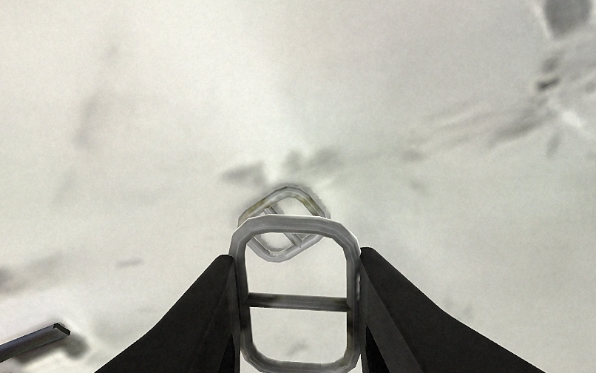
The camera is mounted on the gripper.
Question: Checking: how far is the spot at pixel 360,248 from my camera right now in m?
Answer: 0.111 m

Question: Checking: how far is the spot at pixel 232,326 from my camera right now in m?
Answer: 0.104 m

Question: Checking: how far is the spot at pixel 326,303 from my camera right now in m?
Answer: 0.113 m

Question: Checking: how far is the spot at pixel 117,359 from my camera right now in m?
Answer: 0.072 m

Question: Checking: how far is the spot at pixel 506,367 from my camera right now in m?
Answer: 0.065 m

